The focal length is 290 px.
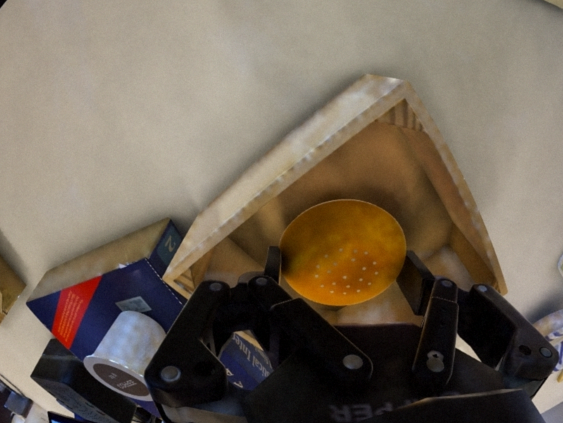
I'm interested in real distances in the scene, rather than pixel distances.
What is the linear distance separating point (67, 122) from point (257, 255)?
0.164 m

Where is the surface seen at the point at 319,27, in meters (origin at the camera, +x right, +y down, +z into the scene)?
(0.019, -0.094, 0.126)

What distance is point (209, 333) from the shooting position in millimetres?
91

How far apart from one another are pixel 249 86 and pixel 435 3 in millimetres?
114

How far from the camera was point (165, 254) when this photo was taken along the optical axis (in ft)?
0.531

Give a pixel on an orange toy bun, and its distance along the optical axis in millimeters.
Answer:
[355, 256], 138 millimeters

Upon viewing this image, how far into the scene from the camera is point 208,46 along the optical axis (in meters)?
0.133

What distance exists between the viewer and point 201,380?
66mm

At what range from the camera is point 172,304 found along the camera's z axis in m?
0.161

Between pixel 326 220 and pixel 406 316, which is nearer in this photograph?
pixel 326 220

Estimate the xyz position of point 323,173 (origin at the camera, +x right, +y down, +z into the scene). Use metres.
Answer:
(0.024, -0.021, 0.161)

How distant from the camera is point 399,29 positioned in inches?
4.82

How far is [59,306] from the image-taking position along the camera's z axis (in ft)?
0.574

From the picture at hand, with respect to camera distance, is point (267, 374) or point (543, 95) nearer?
point (543, 95)

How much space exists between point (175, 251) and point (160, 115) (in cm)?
8.4

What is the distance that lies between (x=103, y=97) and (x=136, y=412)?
0.555 meters

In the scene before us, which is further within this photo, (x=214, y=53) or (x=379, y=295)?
(x=379, y=295)

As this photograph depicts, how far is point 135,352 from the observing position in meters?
0.139
